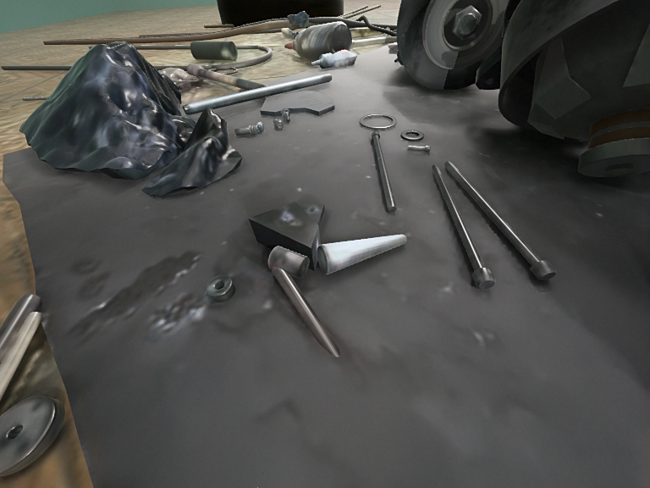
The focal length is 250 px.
1. What distance separates the spot at pixel (348, 100) from the small black bag located at (203, 145) (centimetres)? Digits only.
19.3
2. What distance separates the grey angular block located at (299, 237) from the black plastic bag located at (79, 129) (centimetres)? Digits only.
21.8
3. What distance separates the spot at pixel (321, 436) from the silver-white tapered cylinder located at (331, 254) (centimetres)? Digits only.
6.6
4. What distance separates the spot at pixel (537, 229) from the spot at pixel (581, 176) (centimetres)? Digits only.
7.7
5. What distance separates the spot at pixel (400, 116) from the spot at pixel (282, 211) (centimetres)? Digits only.
19.9
6. Which is the more faraway one, the black plastic bag located at (79, 129) or the grey angular block located at (299, 237)?
black plastic bag
7. Estimate how far from the lens the spot at pixel (400, 116) is. Answer in centimetres. Digits only.
25.9
